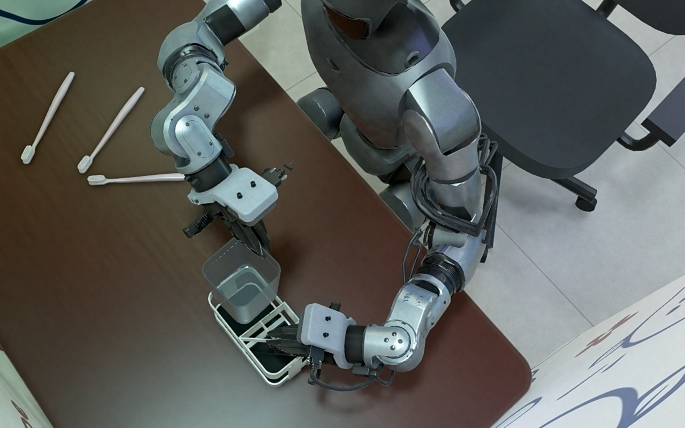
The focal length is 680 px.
The translucent cup near (224, 271) has a depth from the camera of 884 mm.
The toothbrush near (58, 97) has a depth from the camera of 1148 mm.
Pixel (523, 194) has a depth from the camera of 2004 mm.
Pixel (205, 85) has a depth from the camera of 731 mm.
Pixel (129, 408) has a depth from the camera of 970 mm.
Pixel (561, 215) has a depth from the camera of 1987 mm.
The direct distance between pixel (523, 194) and the toothbrush near (58, 97) works out to 1331 mm.
